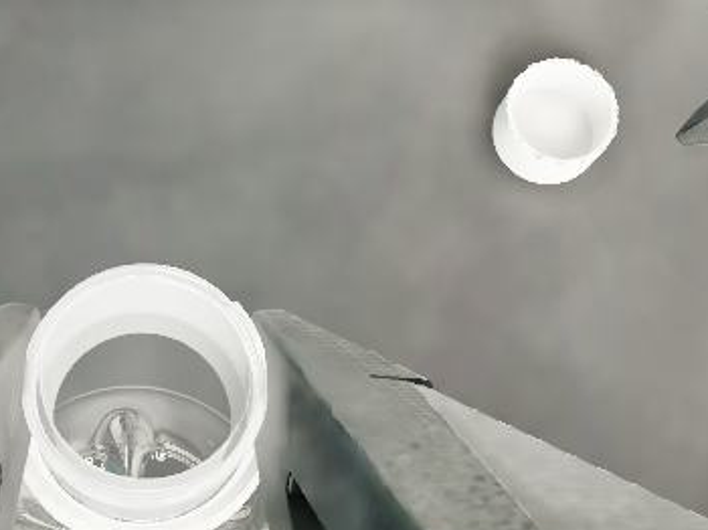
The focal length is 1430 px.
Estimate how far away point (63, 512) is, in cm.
16.3
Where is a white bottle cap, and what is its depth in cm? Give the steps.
Location: (581, 118)
Endpoints: (505, 164), (601, 77)
Apparent span = sqrt((601 - 505)^2 + (164 - 77)^2) = 130 px
Physical span: about 3.4 cm
Depth = focal length * physical span / apparent span = 1430 * 3.4 / 130 = 37.4 cm
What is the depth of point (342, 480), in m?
0.117
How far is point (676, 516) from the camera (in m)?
0.099
